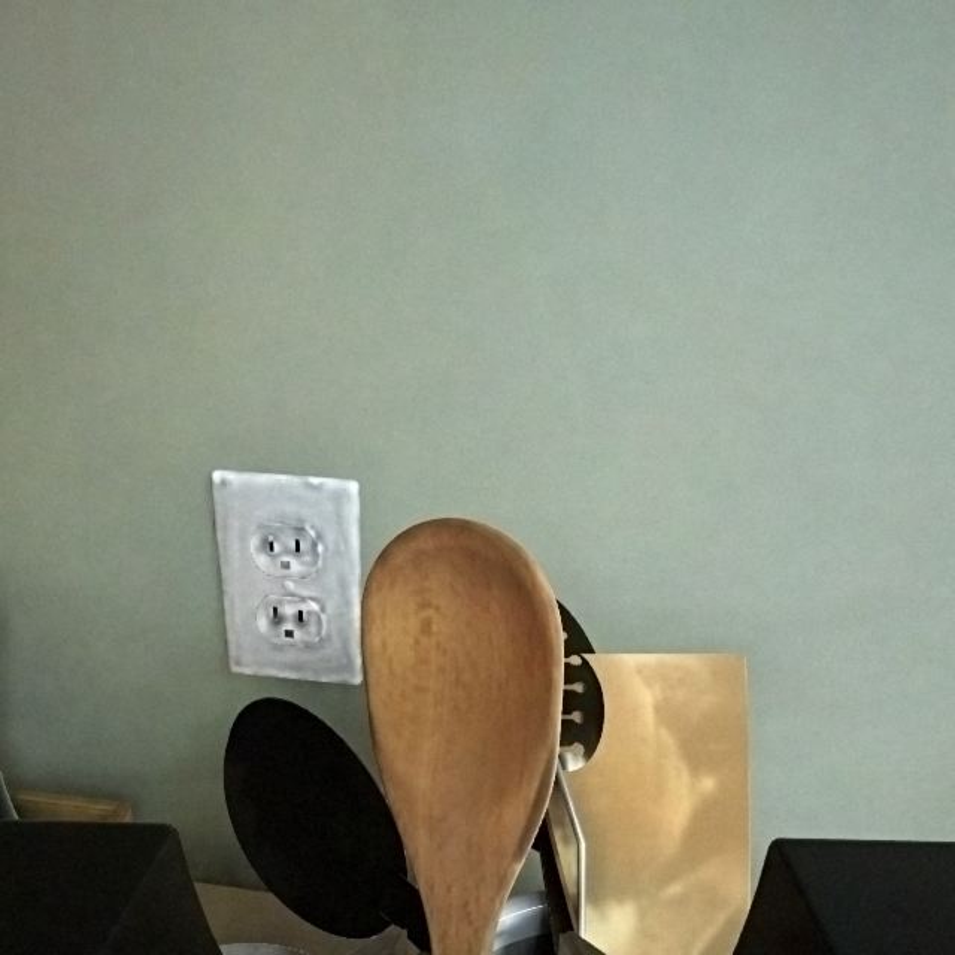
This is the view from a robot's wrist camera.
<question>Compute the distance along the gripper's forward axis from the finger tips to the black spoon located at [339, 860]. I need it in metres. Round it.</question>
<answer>about 0.11 metres</answer>
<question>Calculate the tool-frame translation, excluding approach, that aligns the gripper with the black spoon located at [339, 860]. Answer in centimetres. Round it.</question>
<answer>5 centimetres to the left and 9 centimetres down</answer>
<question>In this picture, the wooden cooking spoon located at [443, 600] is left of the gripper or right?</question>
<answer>left</answer>
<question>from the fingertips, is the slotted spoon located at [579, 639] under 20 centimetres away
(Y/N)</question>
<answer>Y</answer>
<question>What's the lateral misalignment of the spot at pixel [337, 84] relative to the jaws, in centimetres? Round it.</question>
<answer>6 centimetres to the left</answer>
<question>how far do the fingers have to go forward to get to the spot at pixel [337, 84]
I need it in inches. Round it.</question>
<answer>about 8 inches</answer>
